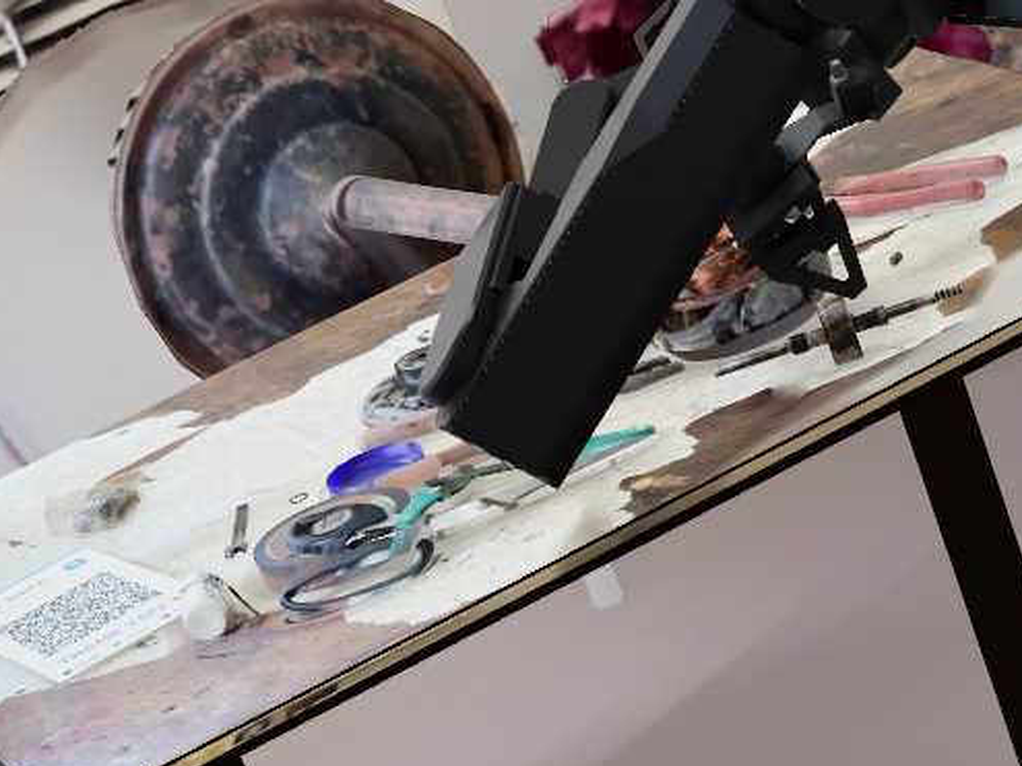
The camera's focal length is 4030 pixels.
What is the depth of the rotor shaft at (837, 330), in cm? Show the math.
Physical size ≈ 4.9 cm
Edges: (819, 301), (856, 361)
Size in pixels = √((856 - 819)² + (361 - 301)²) = 70 px
Depth = focal length · physical size / size in pixels = 4030 · 4.9 / 70 = 282.1 cm
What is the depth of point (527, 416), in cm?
244.7
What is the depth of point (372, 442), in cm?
297.2
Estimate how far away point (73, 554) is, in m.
2.979
